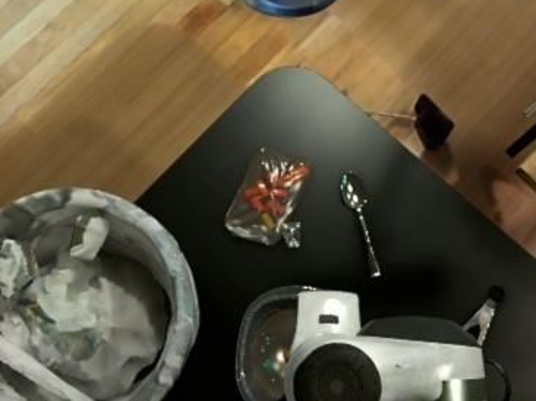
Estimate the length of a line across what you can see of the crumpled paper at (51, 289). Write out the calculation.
Real size ≈ 22.3 cm
Edges: (1, 244), (141, 370)
Size in the image = sqrt((141 - 1)^2 + (370 - 244)^2) = 188 px
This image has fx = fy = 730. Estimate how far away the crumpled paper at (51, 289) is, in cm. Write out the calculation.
Depth = focal length * real size / size in the image = 730 * 22.3 / 188 = 86.6 cm
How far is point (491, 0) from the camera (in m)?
1.938
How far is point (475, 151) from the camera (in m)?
1.835
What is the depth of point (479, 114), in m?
1.859
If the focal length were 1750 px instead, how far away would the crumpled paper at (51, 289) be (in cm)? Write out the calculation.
Depth = focal length * real size / size in the image = 1750 * 22.3 / 188 = 207.6 cm
